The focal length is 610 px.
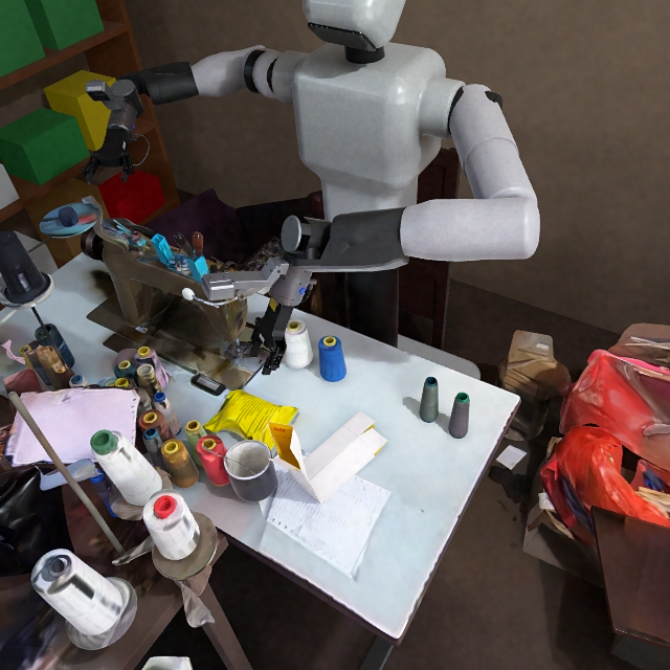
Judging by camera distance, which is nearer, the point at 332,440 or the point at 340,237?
the point at 340,237

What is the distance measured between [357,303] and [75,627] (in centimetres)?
90.3

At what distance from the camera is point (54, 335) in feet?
4.19

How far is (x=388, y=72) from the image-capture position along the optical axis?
3.438 ft

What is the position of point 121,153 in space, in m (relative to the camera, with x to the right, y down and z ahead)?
(-0.479, -0.409, 1.364)

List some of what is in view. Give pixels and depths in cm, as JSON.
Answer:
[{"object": "tall white thread cone", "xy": [77, 581], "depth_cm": 78.3}]

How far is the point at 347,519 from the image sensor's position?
3.464ft

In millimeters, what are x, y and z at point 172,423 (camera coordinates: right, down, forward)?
(-316, 172, 1178)

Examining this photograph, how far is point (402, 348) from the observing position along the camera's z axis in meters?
1.97

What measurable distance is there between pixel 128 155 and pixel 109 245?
227 millimetres

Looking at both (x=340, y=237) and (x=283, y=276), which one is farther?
(x=283, y=276)

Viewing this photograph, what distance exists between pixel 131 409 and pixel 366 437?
437 mm

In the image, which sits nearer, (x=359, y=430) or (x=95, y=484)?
(x=95, y=484)

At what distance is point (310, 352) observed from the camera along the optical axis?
1297mm

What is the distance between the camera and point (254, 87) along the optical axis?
1.24 meters

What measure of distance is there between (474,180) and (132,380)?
736 mm

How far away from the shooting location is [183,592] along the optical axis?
0.95 m

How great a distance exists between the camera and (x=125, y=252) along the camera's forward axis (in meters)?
1.27
